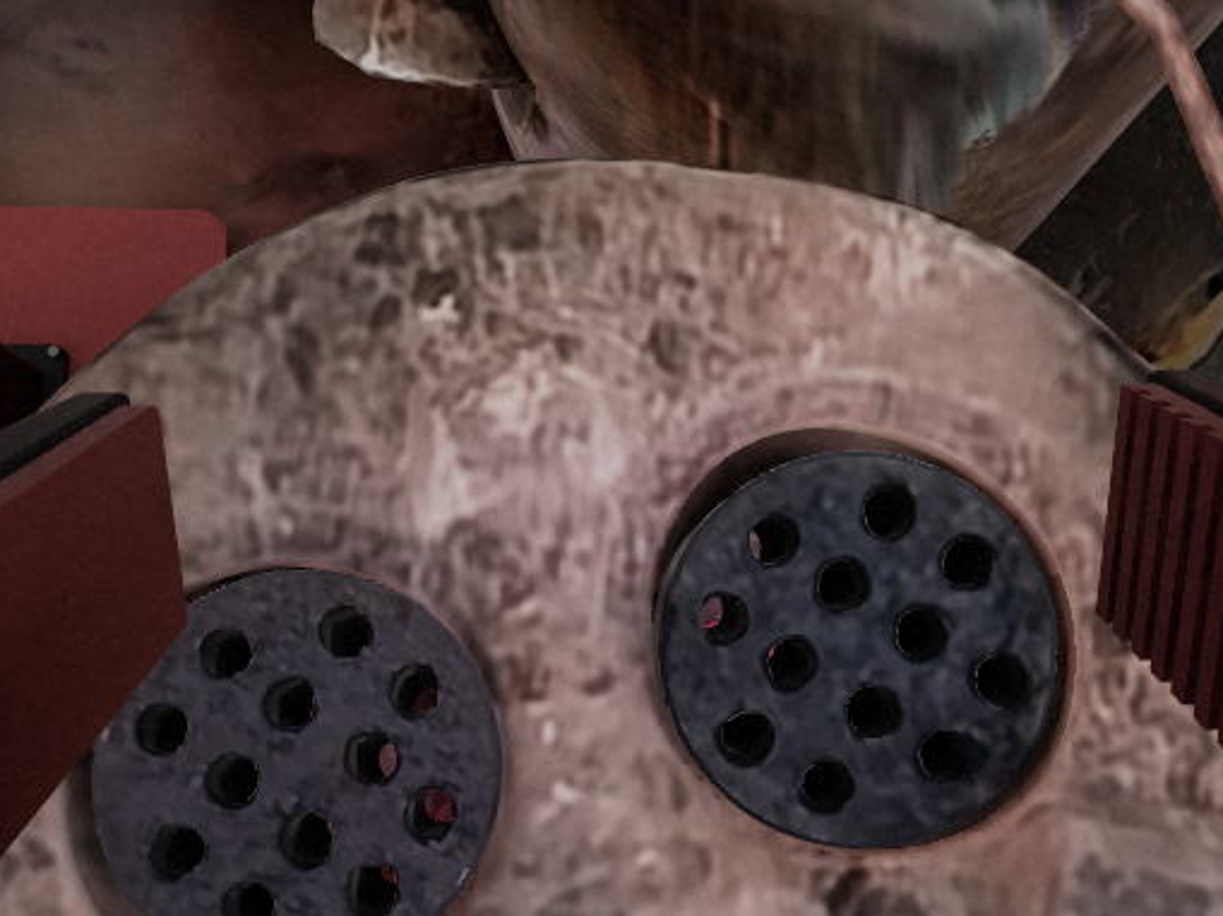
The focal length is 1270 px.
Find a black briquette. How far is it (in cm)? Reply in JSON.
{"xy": [957, 647], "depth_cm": 31.9}
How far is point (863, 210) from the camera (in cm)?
32.6
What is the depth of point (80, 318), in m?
1.181
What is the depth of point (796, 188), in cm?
32.7
